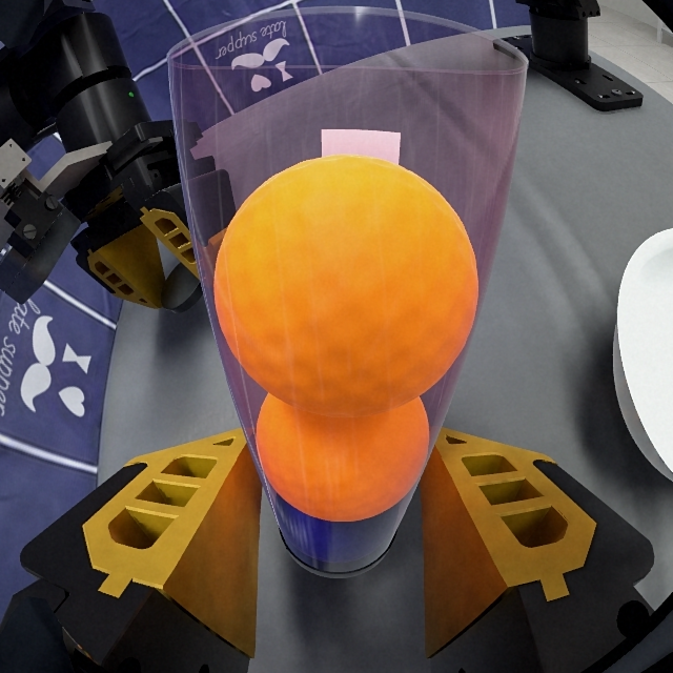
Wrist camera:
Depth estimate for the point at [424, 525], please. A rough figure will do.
The point at [424, 525] sits about 8 centimeters away.
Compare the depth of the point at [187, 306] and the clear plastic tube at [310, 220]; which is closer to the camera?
That would be the clear plastic tube at [310, 220].
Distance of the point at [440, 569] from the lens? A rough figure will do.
Its depth is about 6 centimeters.
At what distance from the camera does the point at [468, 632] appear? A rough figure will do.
Looks like 4 centimeters.
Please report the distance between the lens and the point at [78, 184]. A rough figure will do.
The camera is 14 centimeters from the point at [78, 184].
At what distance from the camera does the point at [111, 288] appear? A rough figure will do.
Somewhere near 19 centimeters.
